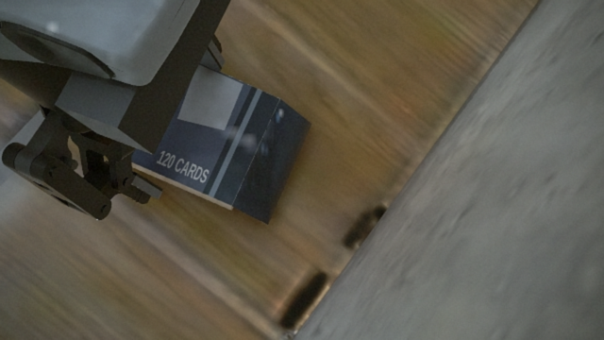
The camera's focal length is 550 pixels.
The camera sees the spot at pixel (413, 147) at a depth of 40.6 centimeters.
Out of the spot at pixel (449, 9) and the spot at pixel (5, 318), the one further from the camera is the spot at pixel (449, 9).
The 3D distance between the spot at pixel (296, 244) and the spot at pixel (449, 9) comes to 21.8 centimeters.
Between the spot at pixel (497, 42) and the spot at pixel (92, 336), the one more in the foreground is the spot at pixel (92, 336).
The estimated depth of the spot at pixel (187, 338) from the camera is 36.6 centimeters.
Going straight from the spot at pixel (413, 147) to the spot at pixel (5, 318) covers 30.2 centimeters.
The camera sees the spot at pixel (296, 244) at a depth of 38.5 centimeters.
